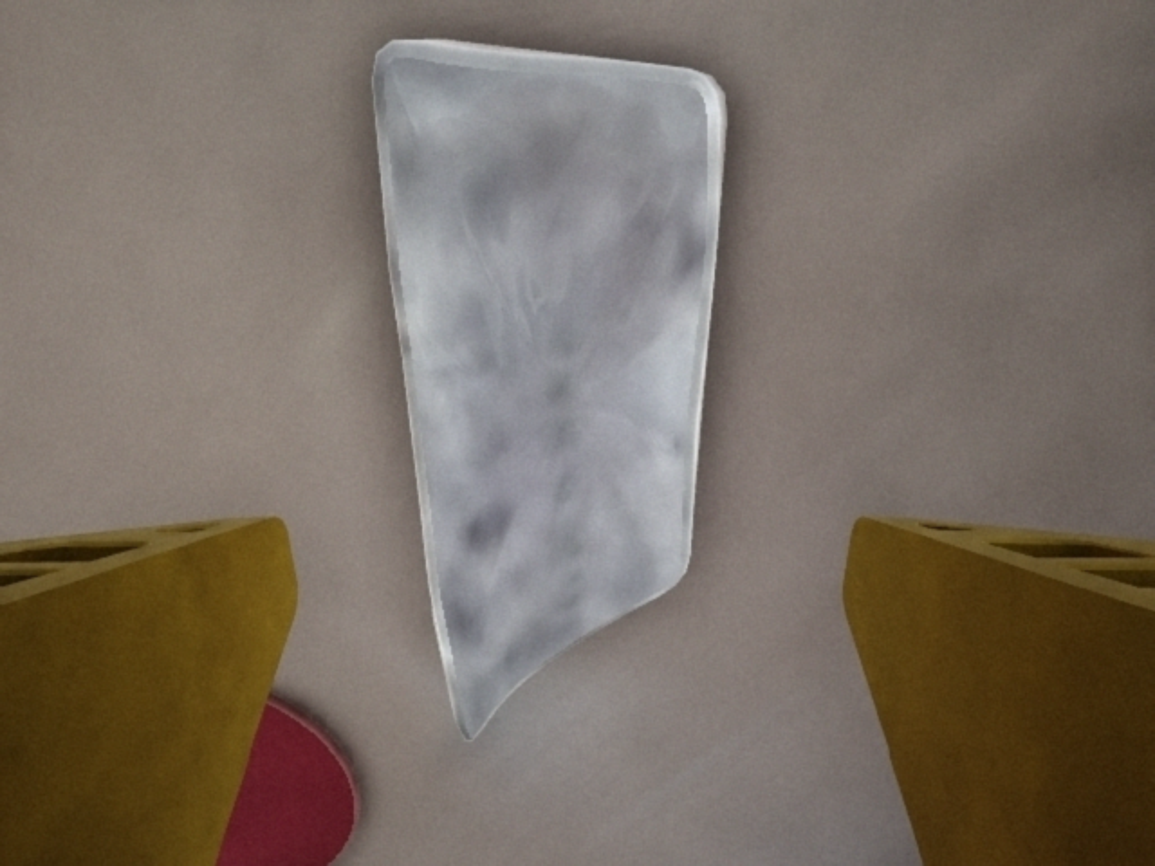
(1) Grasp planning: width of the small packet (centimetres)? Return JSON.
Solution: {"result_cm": 5.2}
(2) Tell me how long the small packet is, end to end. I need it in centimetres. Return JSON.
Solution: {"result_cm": 10.2}
